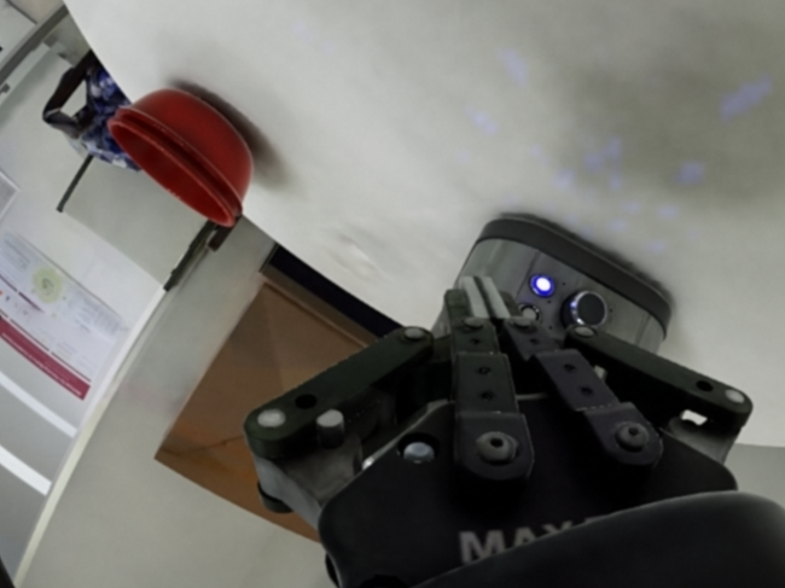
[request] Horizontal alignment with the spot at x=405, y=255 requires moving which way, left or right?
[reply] Left.
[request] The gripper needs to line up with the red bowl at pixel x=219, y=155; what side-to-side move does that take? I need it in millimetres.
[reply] Left by 179 millimetres.
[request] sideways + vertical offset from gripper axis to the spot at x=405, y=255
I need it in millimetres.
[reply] Left by 20 millimetres / down by 79 millimetres.
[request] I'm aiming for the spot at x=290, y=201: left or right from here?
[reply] Left.
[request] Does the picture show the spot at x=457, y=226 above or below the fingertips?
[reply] Above.
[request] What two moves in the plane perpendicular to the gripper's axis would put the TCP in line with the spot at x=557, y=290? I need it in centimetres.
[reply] Right by 6.4 centimetres / down by 2.7 centimetres.
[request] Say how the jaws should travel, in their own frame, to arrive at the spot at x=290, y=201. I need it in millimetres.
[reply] Left by 150 millimetres / down by 35 millimetres / forward by 327 millimetres.
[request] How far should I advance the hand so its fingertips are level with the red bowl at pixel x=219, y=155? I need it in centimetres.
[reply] 19.9 centimetres.
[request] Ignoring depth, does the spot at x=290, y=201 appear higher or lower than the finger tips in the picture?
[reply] Higher.
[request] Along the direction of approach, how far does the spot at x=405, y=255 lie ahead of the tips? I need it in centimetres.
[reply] 26.9 centimetres.
